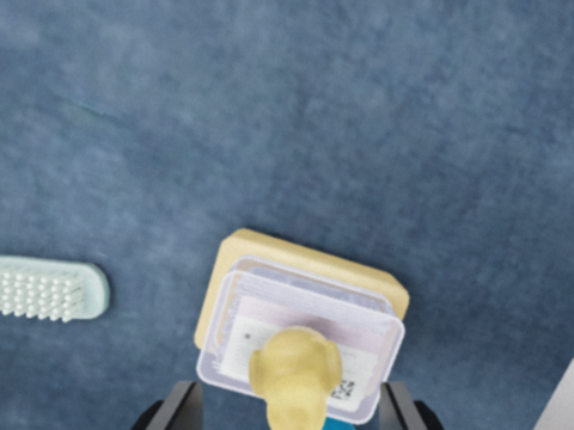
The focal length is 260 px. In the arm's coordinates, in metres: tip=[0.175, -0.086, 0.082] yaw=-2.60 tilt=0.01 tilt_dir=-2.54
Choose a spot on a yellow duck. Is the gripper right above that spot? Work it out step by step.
Yellow duck: pixel (291, 363)
Going straight down, the gripper lands at: (294, 350)
Gap right in the image ≈ -0.001 m
Gap up in the image ≈ 0.011 m (as if seen from straight overhead; perspective puts the point's pixel below the landing spot)
Image right, in the arm's axes = (cos(yaw), sin(yaw)) = (cos(-2.60), sin(-2.60)) = (-0.857, -0.516)
Image up, in the arm's axes = (-sin(yaw), cos(yaw)) = (0.516, -0.857)
Move = gap right × image right + gap up × image up = -0.001 × (-0.857, -0.516) + 0.011 × (0.516, -0.857) = (0.007, -0.009) m
Target = tip + move = (0.175, -0.086) + (0.007, -0.009) = (0.182, -0.095) m
Length of the move = √(0.007² + (-0.009)²) = 0.011 m
Lined up (within 0.02 m)? 0.011 < 0.02, so yes
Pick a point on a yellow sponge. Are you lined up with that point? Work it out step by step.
Yellow sponge: pixel (356, 272)
Going straight down, the gripper lands at: (294, 350)
Gap right in the image ≈ 0.034 m
Gap up in the image ≈ 0.027 m
Image right, in the arm's axes = (cos(yaw), sin(yaw)) = (cos(-2.60), sin(-2.60)) = (-0.857, -0.516)
Image up, in the arm's axes = (-sin(yaw), cos(yaw)) = (0.516, -0.857)
Move = gap right × image right + gap up × image up = 0.034 × (-0.857, -0.516) + 0.027 × (0.516, -0.857) = (-0.015, -0.041) m
Target = tip + move = (0.175, -0.086) + (-0.015, -0.041) = (0.160, -0.127) m
Length of the move = √((-0.015)² + (-0.041)²) = 0.044 m
Lined up (within 0.02 m)? 0.044 ≥ 0.02, so no
